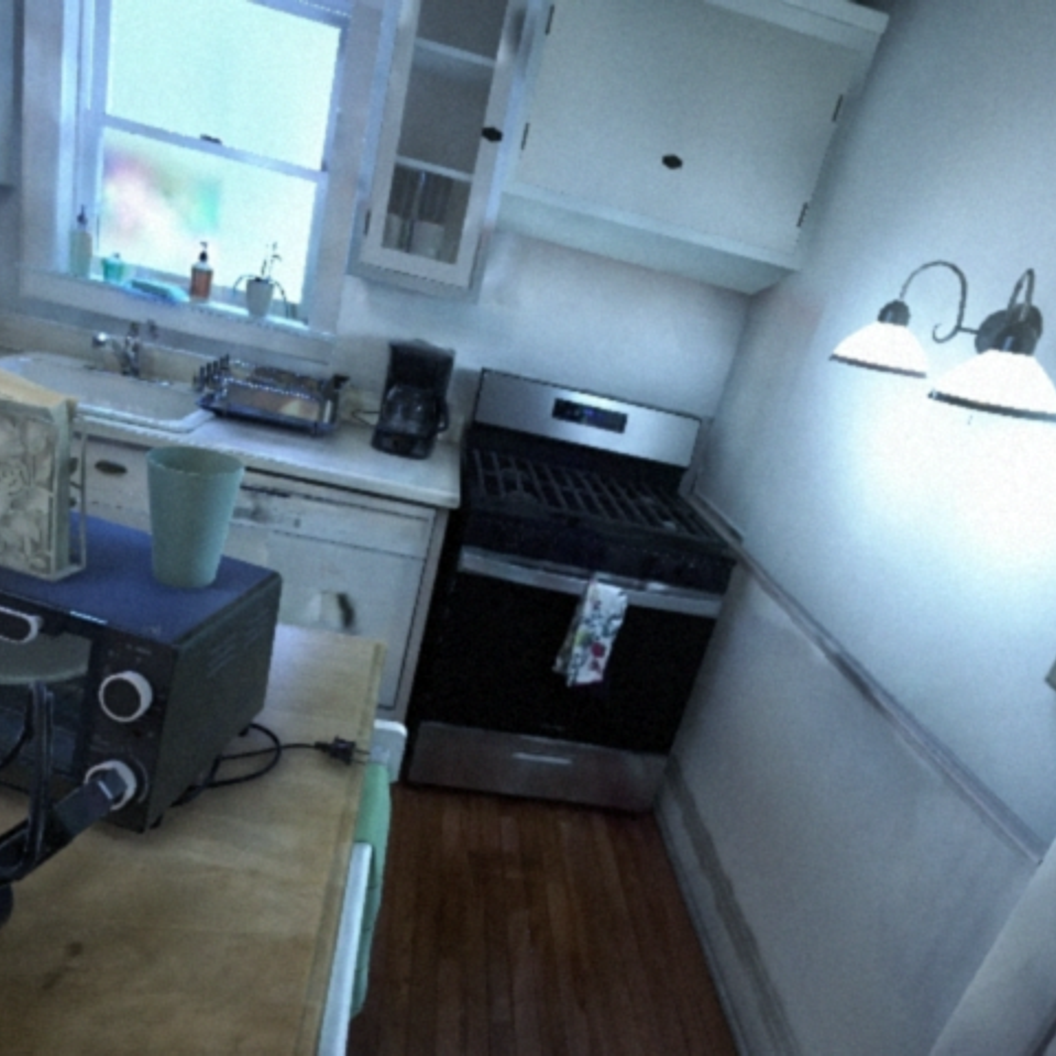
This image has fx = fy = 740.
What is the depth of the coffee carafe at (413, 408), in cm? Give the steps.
True size ≈ 19.5 cm
Edge pixels: (383, 408), (448, 408)
Apparent size = 448 − 383 = 65 px
Depth = focal length × true size / apparent size = 740 × 19.5 / 65 = 222.0 cm
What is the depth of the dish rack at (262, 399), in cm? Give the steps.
True size ≈ 40.8 cm
Edge pixels: (198, 379), (340, 417)
Apparent size = √((340 − 198)² + (417 − 379)²) = 147 px
Depth = focal length × true size / apparent size = 740 × 40.8 / 147 = 205.4 cm
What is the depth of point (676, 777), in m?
2.316
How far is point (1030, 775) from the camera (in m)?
1.116
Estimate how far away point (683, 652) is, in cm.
212.5
